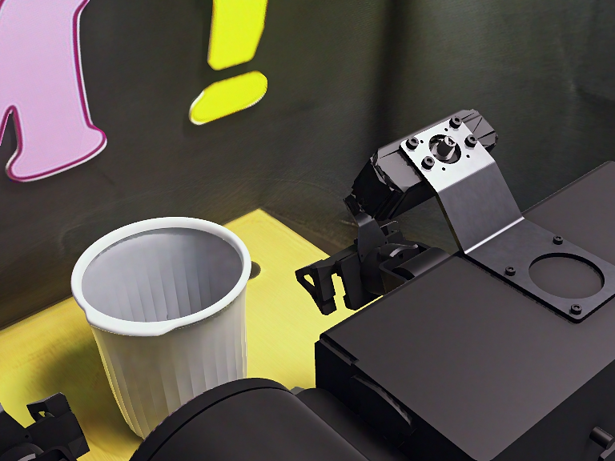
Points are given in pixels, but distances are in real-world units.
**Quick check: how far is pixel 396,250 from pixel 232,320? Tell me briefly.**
Looks like 0.26 meters.

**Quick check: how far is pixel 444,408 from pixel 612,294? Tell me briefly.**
Looks like 0.12 meters.

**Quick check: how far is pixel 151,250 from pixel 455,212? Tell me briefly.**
Looks like 0.80 meters.

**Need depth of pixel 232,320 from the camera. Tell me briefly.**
Roughly 1.07 meters.

